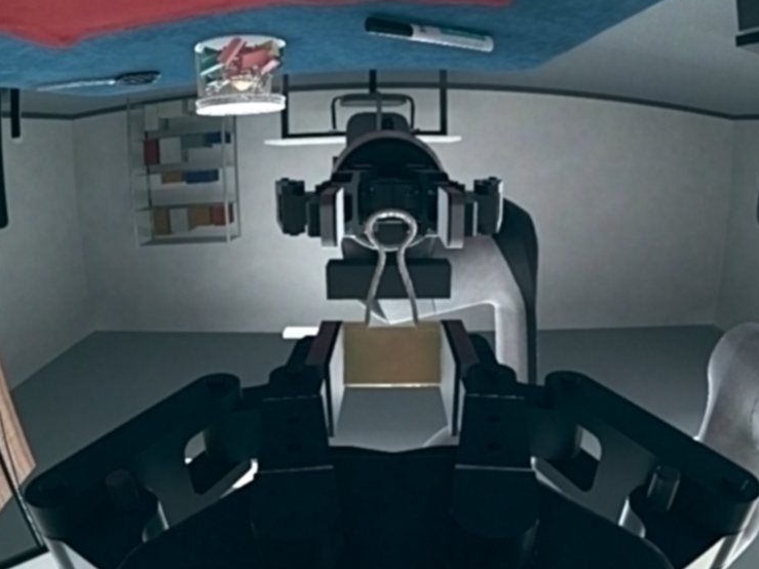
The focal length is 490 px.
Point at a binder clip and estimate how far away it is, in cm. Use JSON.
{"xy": [395, 365], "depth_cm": 15.6}
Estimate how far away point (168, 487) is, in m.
0.089
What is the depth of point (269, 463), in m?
0.073
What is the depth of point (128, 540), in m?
0.068
